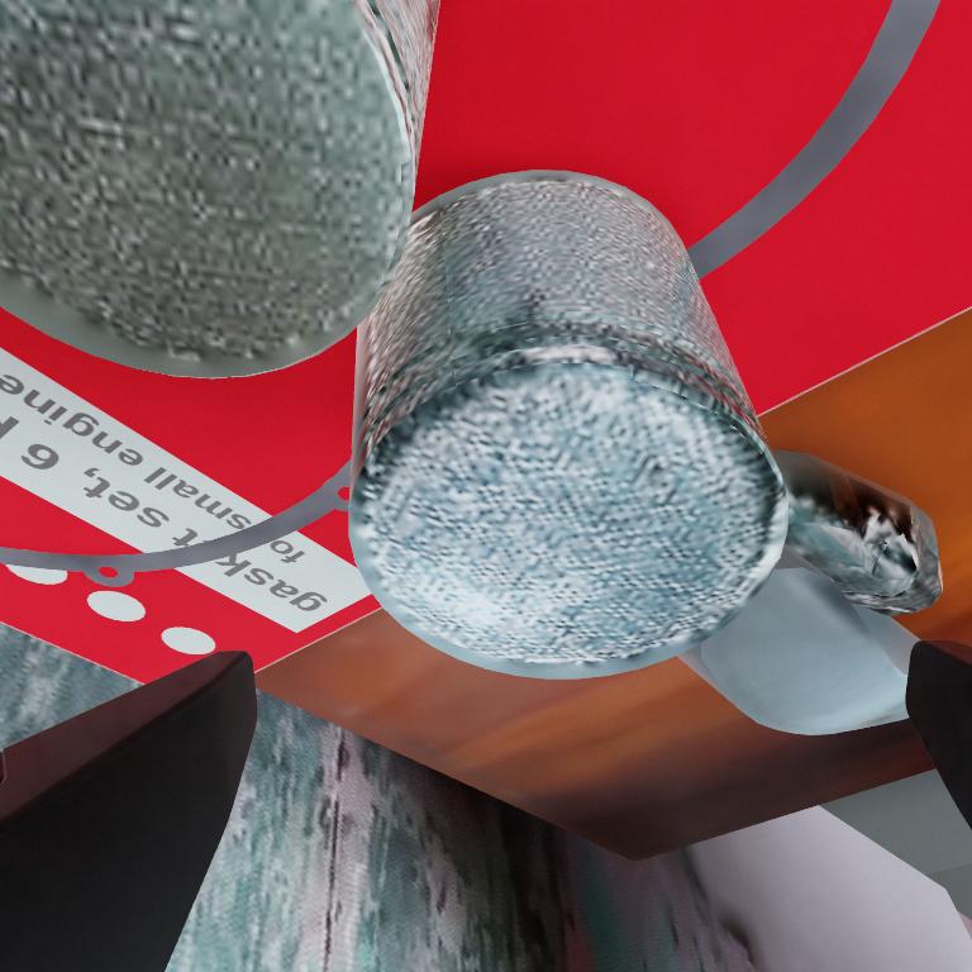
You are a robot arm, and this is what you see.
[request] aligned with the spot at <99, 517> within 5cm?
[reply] No
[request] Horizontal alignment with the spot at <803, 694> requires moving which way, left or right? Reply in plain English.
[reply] In this image, the spot at <803, 694> sits on the gripper's right.
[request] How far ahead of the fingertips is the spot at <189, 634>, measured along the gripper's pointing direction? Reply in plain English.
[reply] Moving straight along its axis, the tool tip reaches the level of the spot at <189, 634> after 11.9cm.
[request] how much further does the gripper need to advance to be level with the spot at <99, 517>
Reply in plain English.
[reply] For the fingertips to be even with the spot at <99, 517>, the arm must advance 9.2cm.
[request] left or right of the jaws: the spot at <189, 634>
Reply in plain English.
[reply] The side of the gripper that the spot at <189, 634> is on is the left.
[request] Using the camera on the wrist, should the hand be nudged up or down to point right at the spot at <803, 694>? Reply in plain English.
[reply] In the camera picture, the vertical way to aim at the spot at <803, 694> is down.
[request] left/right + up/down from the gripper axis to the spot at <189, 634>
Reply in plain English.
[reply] To line the gripper up with the spot at <189, 634> in its own frame, it should move 10.0cm to the left and 5.0cm down.
